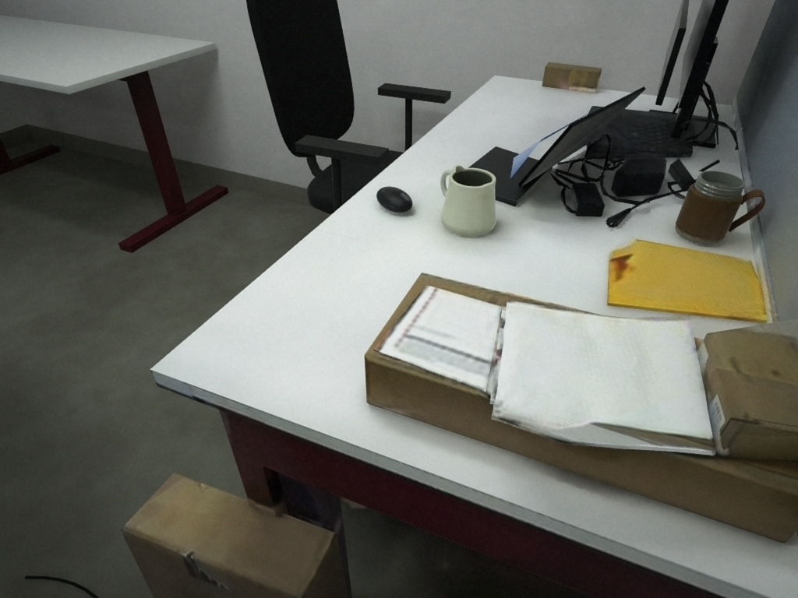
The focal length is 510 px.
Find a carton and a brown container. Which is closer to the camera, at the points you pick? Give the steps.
Carton: at (553, 75), depth ≈ 164.5 cm
Brown container: at (712, 211), depth ≈ 86.9 cm
Compare the depths: 86.9 < 164.5
Closer: brown container
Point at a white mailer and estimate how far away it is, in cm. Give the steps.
Location: (586, 400)
Edges: (499, 369), (703, 387)
Size in pixels = √((703 − 499)² + (387 − 369)²) = 205 px
Actual size ≈ 20.7 cm
Distance = focal length × actual size / size in pixels = 510 × 20.7 / 205 = 51.5 cm
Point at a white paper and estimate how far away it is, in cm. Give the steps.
Location: (463, 323)
Edges: (401, 315), (493, 349)
Size in pixels = √((493 − 401)² + (349 − 315)²) = 98 px
Actual size ≈ 11.8 cm
Distance = focal length × actual size / size in pixels = 510 × 11.8 / 98 = 61.4 cm
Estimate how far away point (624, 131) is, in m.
1.312
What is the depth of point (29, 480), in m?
1.376
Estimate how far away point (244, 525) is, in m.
0.796
